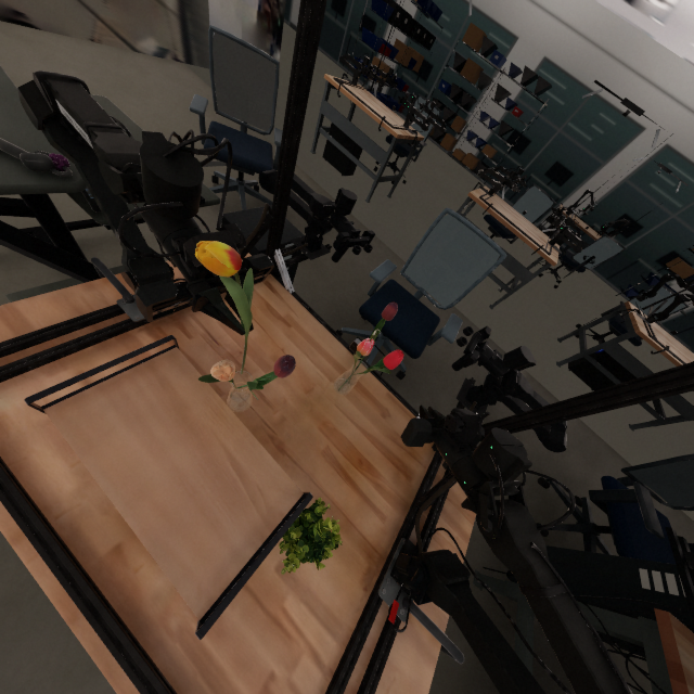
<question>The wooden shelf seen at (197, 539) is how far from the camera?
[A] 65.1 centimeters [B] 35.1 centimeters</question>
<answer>[B]</answer>
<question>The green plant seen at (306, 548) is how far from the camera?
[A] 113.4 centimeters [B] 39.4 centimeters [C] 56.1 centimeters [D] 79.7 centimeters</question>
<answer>[B]</answer>
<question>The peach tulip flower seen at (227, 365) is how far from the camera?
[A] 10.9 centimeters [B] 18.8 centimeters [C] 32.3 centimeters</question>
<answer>[C]</answer>
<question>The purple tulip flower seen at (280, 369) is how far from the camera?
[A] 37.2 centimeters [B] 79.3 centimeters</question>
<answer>[A]</answer>
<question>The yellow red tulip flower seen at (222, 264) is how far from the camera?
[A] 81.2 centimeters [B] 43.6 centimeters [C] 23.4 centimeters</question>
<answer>[C]</answer>
